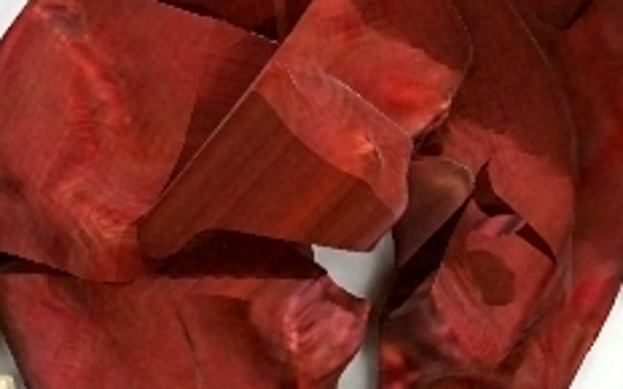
<question>Give me the range from the camera to the red shirt located at <154, 148>. Measure in feet.</question>
<answer>4.9</answer>
<question>From the camera, how far is point <567, 95> (feet)?</question>
<answer>5.2</answer>
<question>What's the z-distance of point <455, 189> from the camera (feet)?</question>
<answer>4.8</answer>
<question>Please estimate how far point <543, 352> lies from point <224, 148>. Measure in feet.</question>
<answer>0.6</answer>
<question>Estimate the real-world distance between point <567, 95> and the red shirt located at <154, 148>. Measure in feet.</question>
<answer>0.6</answer>
<question>the depth at point <543, 352> (feet)?</question>
<answer>5.1</answer>
